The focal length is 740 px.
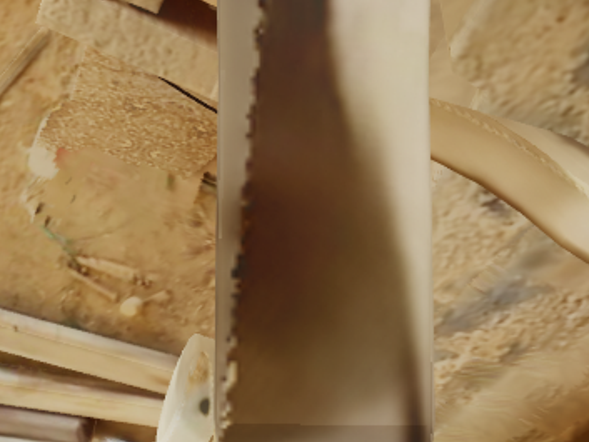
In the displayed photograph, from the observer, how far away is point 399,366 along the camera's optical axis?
67 mm

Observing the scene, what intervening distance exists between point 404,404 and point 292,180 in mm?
22

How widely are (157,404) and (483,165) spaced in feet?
5.68

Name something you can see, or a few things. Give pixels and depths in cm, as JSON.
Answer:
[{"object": "timber", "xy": [2, 379], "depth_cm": 184.3}]

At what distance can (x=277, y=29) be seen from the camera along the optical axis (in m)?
0.07

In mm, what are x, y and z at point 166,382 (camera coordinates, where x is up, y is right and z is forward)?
(-388, -311, 1807)

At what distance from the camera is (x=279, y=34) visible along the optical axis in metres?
0.07

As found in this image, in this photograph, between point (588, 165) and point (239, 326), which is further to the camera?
point (588, 165)

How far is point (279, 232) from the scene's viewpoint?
0.223 ft

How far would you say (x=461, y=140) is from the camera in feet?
0.76

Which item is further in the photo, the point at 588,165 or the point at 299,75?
the point at 588,165

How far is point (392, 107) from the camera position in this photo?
2.70 inches

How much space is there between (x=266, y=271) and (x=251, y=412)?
1.3cm

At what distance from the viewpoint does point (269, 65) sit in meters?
0.07

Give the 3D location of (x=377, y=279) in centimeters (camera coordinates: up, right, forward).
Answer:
(-0.5, 0.8, 6.8)

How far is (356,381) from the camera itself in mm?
67
